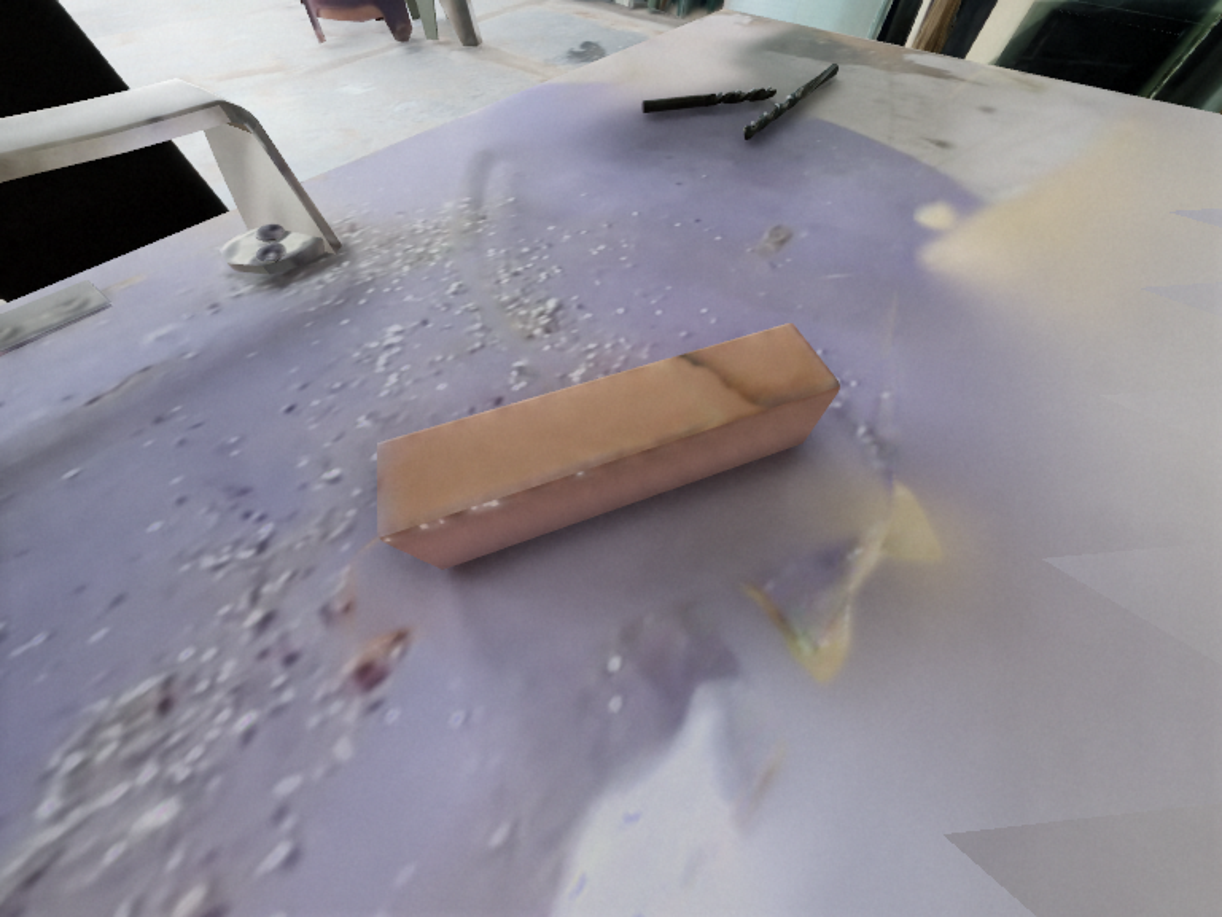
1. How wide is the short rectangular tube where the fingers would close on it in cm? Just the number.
2.3
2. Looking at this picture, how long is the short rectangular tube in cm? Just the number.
7.3
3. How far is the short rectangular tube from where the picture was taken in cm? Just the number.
6.2
